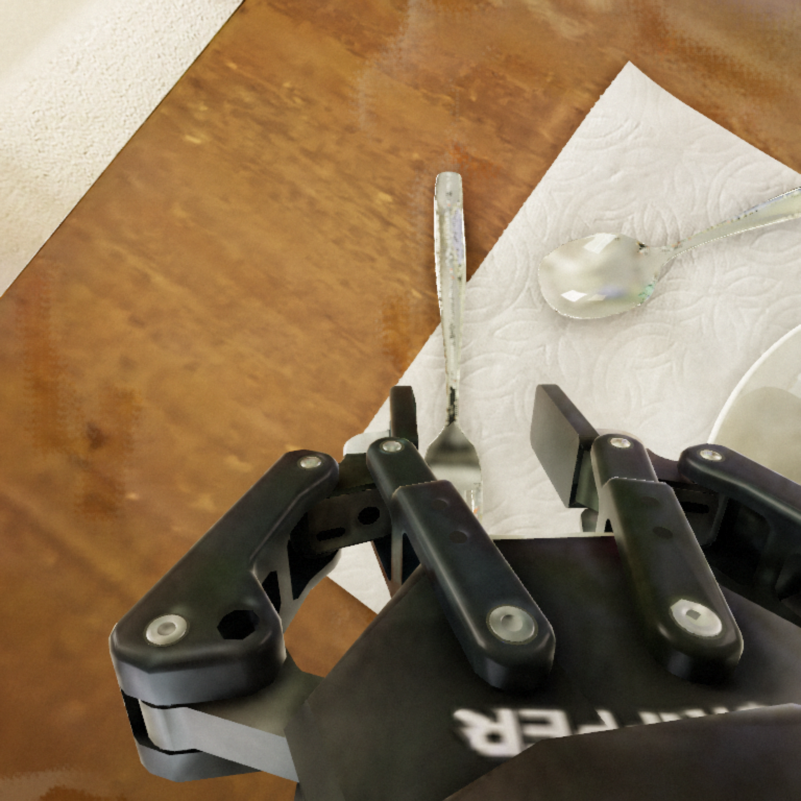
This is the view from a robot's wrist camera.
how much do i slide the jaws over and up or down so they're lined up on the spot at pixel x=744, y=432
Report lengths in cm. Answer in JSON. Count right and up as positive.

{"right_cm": 12, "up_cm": -3}

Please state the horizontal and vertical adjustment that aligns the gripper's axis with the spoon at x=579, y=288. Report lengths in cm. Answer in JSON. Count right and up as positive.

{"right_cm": 6, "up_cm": 2}

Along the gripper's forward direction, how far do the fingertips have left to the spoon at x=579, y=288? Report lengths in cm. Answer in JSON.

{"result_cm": 9}

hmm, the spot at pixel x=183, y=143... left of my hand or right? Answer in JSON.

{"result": "left"}

